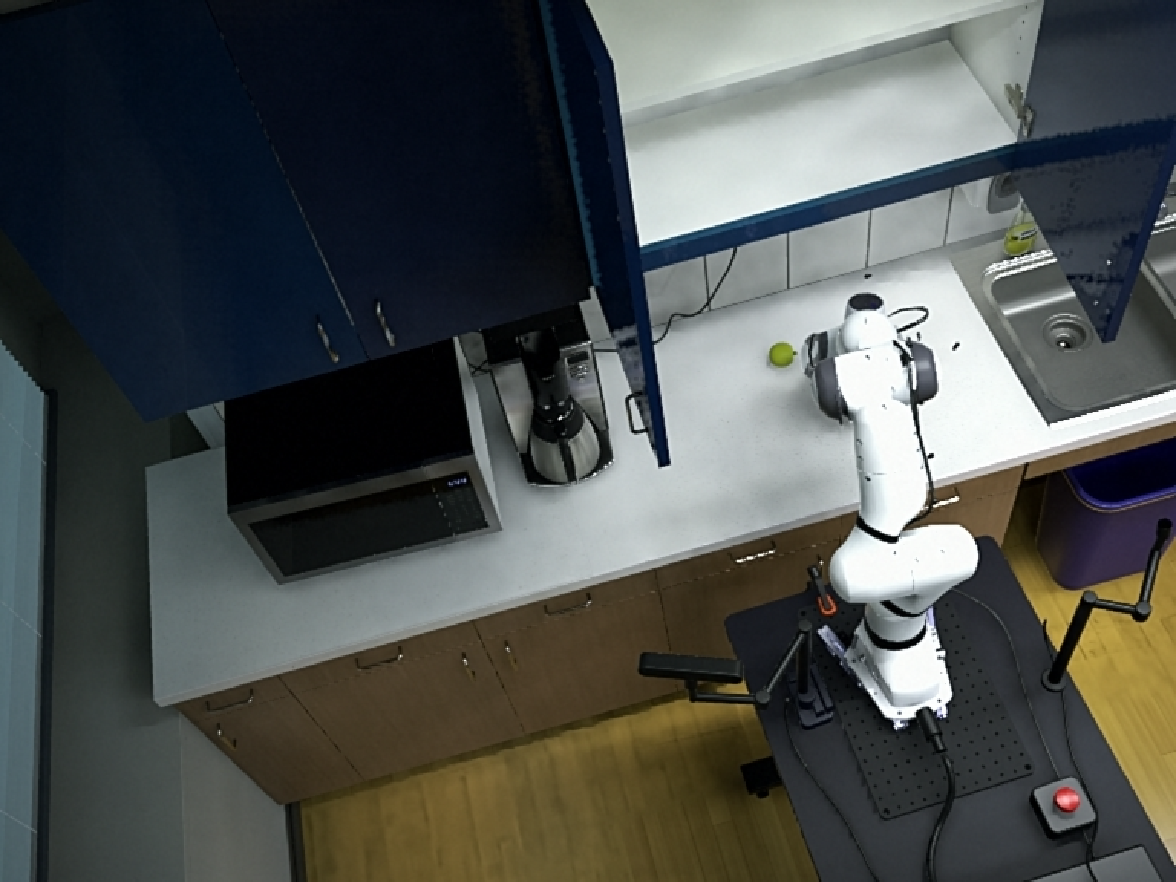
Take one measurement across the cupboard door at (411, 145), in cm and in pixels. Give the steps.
Real span ≈ 43.3 cm
Endpoints: (288, 180), (552, 107)
Apparent span = √((552 − 288)² + (180 − 107)²) = 274 px
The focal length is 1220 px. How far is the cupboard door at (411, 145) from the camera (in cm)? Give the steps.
Depth = focal length × real span ÷ apparent span = 1220 × 43.3 ÷ 274 = 192.8 cm
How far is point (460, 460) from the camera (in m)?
2.445
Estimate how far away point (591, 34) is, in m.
1.432
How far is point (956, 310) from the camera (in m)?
2.900
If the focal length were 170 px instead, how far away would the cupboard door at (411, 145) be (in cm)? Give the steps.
Depth = focal length × real span ÷ apparent span = 170 × 43.3 ÷ 274 = 26.9 cm
